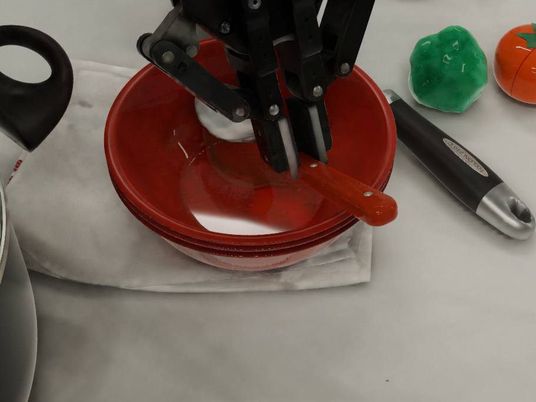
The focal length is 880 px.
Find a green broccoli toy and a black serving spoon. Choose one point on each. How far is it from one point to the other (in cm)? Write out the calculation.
Green broccoli toy: pixel (445, 73), depth ≈ 57.4 cm
Black serving spoon: pixel (449, 166), depth ≈ 53.4 cm
Offset across the image ≈ 6.1 cm
Depth offset = 57.4 - 53.4 = 4.0 cm
Total distance = sqrt(offset across the image^2 + depth offset^2) = sqrt(6.1^2 + 4.0^2) = 7.3 cm
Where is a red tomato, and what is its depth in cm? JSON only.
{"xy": [519, 70], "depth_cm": 58.1}
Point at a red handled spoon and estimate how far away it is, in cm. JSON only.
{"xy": [370, 208], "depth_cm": 39.8}
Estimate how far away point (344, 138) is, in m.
0.536
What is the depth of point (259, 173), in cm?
53.7
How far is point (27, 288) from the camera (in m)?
0.433
